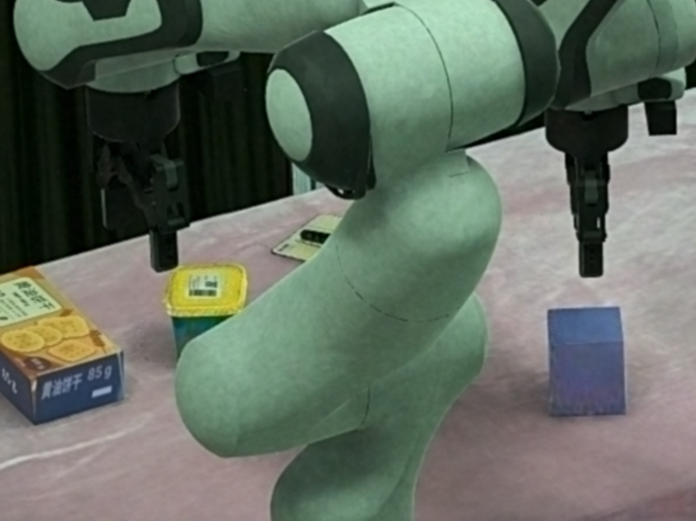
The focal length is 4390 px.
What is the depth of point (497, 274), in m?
4.261
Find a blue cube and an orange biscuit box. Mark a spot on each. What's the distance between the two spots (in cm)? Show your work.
Blue cube: pixel (583, 392), depth ≈ 399.2 cm
Orange biscuit box: pixel (37, 368), depth ≈ 398.6 cm
Difference in the image plane ≈ 49.6 cm
Depth difference = 399.2 - 398.6 = 0.6 cm
Straight-line distance = √(difference in the image plane² + depth difference²) = √(49.6² + 0.6²) = 49.6 cm
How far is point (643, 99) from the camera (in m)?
3.877
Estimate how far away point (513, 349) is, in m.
4.121
